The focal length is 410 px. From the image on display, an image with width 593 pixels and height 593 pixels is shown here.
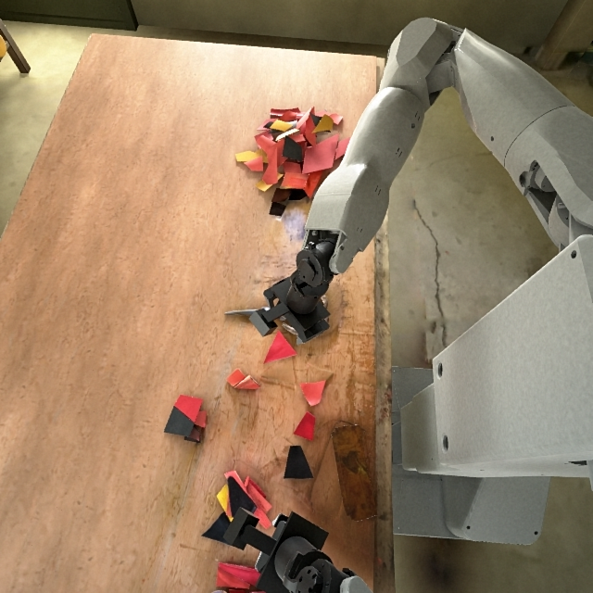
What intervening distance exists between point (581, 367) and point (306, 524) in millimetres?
421

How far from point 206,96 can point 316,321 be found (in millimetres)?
833

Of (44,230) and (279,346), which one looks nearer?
(279,346)

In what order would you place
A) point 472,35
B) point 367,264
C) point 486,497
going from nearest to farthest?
point 472,35 < point 367,264 < point 486,497

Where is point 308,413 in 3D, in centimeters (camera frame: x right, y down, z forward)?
(2.4, 24.0, 84.6)

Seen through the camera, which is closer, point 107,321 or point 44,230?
point 107,321

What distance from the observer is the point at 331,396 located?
86.4 centimetres

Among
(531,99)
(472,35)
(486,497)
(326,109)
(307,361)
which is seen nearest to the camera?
(531,99)

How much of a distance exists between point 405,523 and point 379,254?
31.53 inches

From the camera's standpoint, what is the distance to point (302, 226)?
3.395 feet

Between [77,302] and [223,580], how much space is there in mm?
645

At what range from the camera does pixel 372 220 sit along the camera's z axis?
0.665 m

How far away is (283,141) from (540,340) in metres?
0.844

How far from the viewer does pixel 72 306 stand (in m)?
0.932

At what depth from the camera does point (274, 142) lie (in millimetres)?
1099

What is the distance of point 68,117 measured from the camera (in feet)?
3.812

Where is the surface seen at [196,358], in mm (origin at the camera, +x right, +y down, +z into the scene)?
(-215, 133, 890)

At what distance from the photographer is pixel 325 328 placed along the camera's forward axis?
2.569ft

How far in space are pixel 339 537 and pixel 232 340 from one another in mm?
437

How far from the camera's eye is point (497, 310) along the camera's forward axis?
0.521 metres

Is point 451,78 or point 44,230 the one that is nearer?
point 451,78

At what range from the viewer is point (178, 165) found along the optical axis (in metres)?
1.103

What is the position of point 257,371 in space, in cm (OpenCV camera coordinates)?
(-8.4, 15.9, 88.2)
